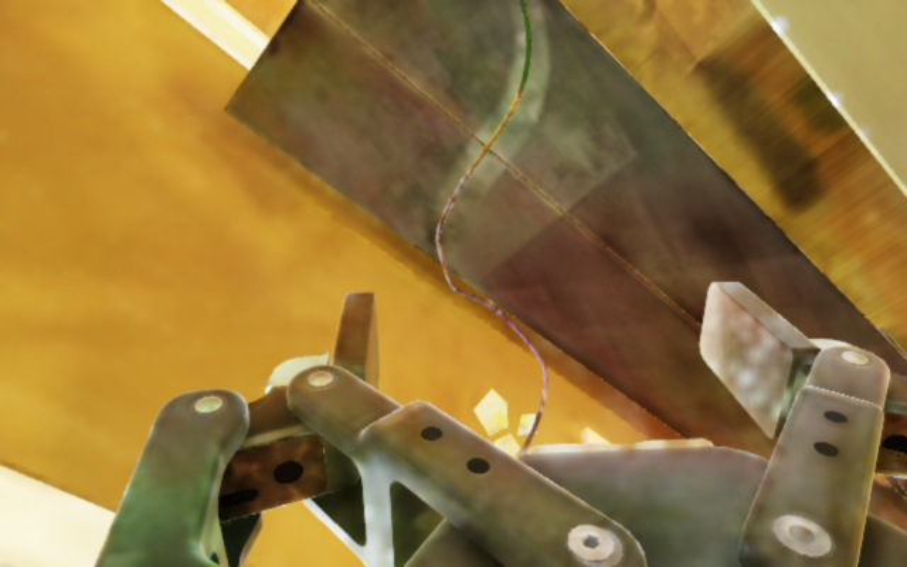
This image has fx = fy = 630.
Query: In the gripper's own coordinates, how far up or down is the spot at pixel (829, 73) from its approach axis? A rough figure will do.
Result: Just 3 cm up.
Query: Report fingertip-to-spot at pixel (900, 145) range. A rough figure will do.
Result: The fingertips are 44 cm from the spot at pixel (900, 145).
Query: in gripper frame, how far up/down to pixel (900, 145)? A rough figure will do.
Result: The up/down move of the end effector in its own frame that lines it up with pixel (900, 145) is 2 cm down.
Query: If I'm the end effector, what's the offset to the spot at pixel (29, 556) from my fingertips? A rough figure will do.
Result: The spot at pixel (29, 556) is 29 cm left, 25 cm down and 16 cm forward.
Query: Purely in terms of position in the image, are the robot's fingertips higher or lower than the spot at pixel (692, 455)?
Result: The robot's fingertips are higher in the image.
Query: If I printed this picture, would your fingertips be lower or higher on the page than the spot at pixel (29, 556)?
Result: In the picture, the fingertips appear higher than the spot at pixel (29, 556).
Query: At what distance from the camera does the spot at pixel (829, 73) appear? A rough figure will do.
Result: Depth: 44 cm.
